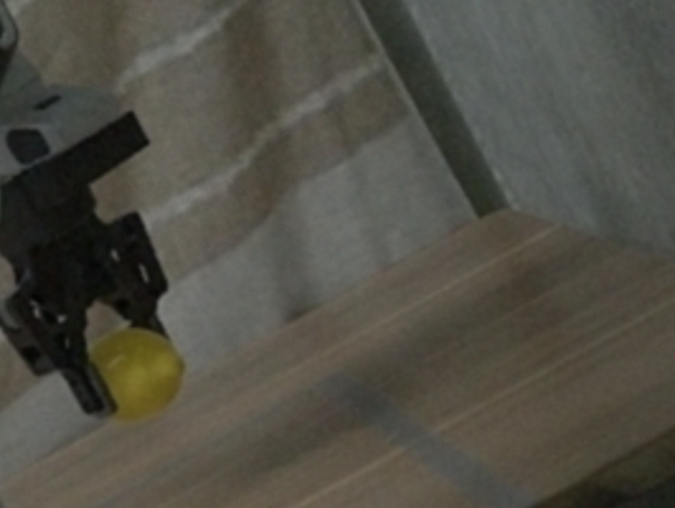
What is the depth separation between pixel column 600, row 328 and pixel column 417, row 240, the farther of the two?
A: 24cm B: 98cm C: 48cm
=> C
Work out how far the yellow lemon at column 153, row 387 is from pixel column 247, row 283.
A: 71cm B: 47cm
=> B
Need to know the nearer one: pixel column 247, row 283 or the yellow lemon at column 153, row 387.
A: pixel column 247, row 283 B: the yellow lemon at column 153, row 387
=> B
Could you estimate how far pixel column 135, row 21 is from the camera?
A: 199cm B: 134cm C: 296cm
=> A
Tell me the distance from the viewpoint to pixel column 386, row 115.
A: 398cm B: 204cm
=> B
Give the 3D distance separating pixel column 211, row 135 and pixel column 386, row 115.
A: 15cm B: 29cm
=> A
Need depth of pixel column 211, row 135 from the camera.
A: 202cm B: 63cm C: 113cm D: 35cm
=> A
